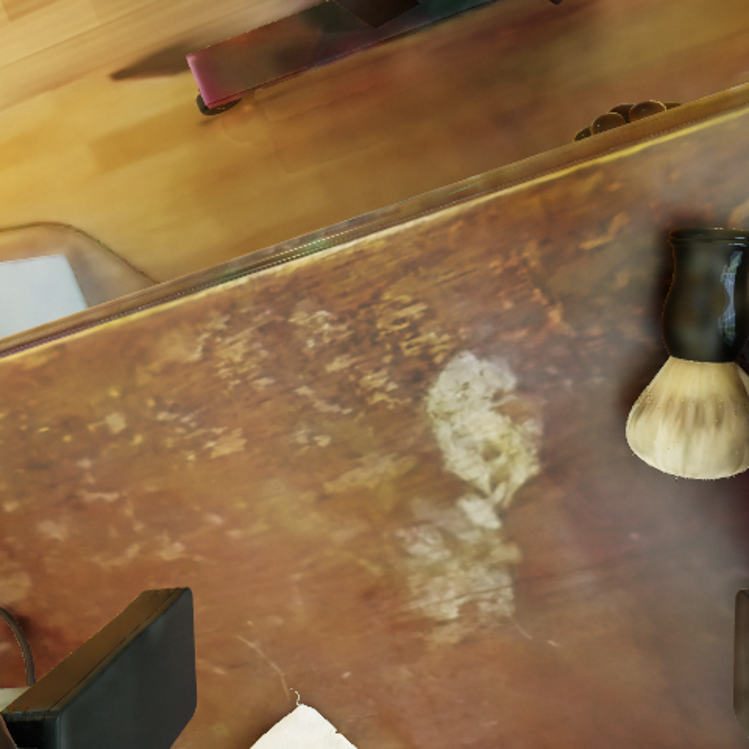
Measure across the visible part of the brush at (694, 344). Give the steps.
Real span ~ 10.0 cm
Endpoints: (694, 227), (694, 477)
Span in the image = 477 - 227 = 250 px
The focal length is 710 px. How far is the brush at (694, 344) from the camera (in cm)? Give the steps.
Depth = focal length * real span / span in the image = 710 * 10.0 / 250 = 28.4 cm
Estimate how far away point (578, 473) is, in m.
0.349
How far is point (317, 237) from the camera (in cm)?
33.8
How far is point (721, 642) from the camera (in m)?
0.364
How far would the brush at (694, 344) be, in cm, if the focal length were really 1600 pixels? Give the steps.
Depth = focal length * real span / span in the image = 1600 * 10.0 / 250 = 64.0 cm
